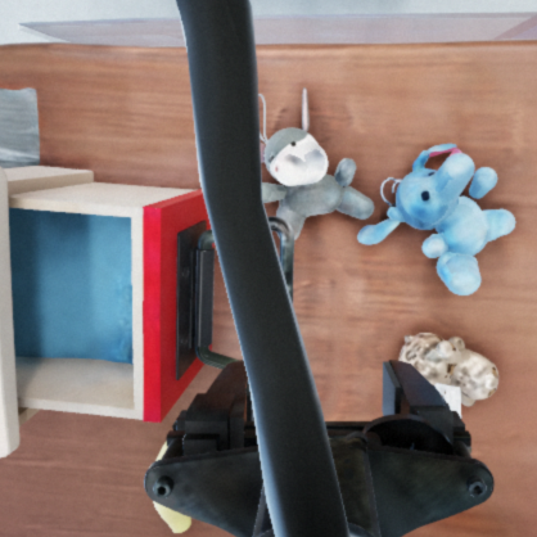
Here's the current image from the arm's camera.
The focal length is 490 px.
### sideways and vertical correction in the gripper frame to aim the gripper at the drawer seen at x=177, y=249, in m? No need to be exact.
Go 0.08 metres left and 0.05 metres up.

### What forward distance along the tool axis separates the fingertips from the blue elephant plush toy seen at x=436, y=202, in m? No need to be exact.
Roughly 0.08 metres.

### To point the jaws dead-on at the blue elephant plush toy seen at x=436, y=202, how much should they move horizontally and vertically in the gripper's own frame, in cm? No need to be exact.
Shift 6 centimetres right and 7 centimetres up.

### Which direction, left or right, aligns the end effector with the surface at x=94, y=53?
My answer: left.

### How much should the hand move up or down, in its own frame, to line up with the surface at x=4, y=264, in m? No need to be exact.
Move 0.04 metres up.

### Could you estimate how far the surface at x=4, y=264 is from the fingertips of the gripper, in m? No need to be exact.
roughly 0.16 metres

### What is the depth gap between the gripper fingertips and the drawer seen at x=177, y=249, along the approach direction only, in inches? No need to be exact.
Something like 2 inches.

